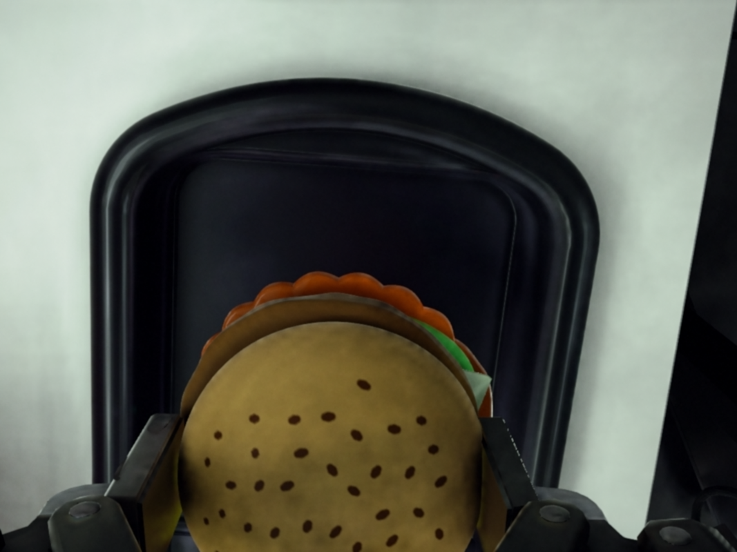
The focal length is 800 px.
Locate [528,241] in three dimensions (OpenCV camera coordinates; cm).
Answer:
(5.2, -1.1, 26.0)

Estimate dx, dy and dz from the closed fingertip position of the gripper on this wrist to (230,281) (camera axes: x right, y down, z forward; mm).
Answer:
(-37, -37, 83)

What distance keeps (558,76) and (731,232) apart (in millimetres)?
907

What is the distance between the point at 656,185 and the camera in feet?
0.88

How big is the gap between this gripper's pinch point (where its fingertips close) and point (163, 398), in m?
0.11

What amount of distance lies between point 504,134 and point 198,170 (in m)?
0.10

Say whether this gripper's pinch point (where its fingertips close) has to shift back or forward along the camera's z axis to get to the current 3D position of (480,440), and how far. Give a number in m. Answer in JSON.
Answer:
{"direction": "back", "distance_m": 0.020}

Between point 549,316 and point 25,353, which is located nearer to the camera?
point 549,316

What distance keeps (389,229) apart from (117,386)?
0.10 m

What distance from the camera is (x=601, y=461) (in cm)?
29.4

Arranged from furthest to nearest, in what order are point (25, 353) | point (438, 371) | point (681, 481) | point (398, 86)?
1. point (681, 481)
2. point (25, 353)
3. point (398, 86)
4. point (438, 371)

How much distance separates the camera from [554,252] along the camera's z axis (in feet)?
0.80

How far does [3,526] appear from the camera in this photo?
29.7 cm

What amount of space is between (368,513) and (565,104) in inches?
6.27

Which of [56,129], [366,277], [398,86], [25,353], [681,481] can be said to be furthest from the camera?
[681,481]

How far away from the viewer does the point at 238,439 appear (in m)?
0.15

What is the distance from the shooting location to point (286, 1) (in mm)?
249

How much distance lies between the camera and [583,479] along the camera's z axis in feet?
0.97

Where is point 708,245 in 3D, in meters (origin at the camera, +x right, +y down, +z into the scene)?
(0.449, -0.040, 1.067)

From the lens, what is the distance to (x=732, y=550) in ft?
0.41

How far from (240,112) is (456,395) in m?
0.11

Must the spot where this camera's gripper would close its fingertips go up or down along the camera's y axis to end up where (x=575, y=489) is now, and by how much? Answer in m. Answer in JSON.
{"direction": "down", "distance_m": 0.040}

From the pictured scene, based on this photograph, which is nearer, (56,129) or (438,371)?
(438,371)

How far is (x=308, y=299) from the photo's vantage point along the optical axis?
17.6 cm

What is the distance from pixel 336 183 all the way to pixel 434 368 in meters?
0.11

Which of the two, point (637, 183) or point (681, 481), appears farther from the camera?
point (681, 481)

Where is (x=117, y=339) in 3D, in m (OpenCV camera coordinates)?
(-0.077, 0.020, 0.246)
